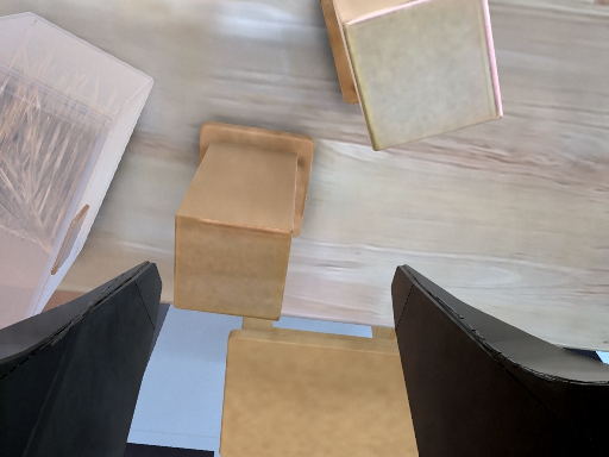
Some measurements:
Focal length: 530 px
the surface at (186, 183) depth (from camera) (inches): 11
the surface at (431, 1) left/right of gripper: right
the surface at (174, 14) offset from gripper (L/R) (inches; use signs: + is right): -2
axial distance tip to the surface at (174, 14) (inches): 5
